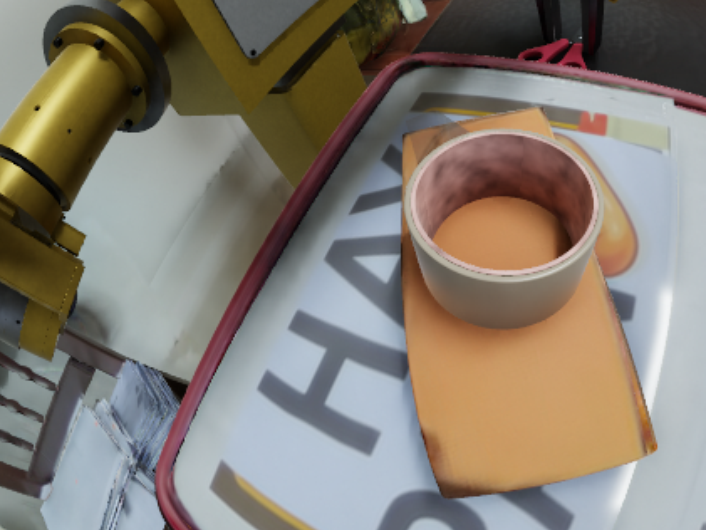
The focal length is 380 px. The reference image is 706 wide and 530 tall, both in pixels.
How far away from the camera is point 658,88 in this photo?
207 millimetres

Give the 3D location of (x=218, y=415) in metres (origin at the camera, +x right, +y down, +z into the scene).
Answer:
(-0.093, 0.100, 0.234)

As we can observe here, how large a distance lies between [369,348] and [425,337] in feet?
0.16

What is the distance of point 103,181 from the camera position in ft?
2.50

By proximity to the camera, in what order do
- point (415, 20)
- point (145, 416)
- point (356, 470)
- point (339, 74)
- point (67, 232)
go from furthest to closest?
point (415, 20) > point (145, 416) > point (339, 74) > point (67, 232) > point (356, 470)

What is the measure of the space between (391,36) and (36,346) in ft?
3.85

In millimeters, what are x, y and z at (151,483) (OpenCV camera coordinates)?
(-364, 376, 526)

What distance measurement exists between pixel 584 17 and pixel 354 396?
0.35 metres

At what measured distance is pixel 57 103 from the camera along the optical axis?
0.23 metres

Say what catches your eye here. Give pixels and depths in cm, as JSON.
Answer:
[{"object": "papers", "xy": [111, 420], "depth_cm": 60.4}, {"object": "orange rectangular slab", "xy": [500, 438], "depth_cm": 13.7}]

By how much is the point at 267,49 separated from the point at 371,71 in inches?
27.63

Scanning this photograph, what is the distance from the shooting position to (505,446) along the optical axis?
0.440ft

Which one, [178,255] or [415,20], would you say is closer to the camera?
[178,255]

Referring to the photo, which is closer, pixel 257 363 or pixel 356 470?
pixel 356 470

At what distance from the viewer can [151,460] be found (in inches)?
23.54

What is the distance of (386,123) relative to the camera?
0.30m

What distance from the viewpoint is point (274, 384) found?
0.750 ft

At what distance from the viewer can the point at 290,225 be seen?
280 mm
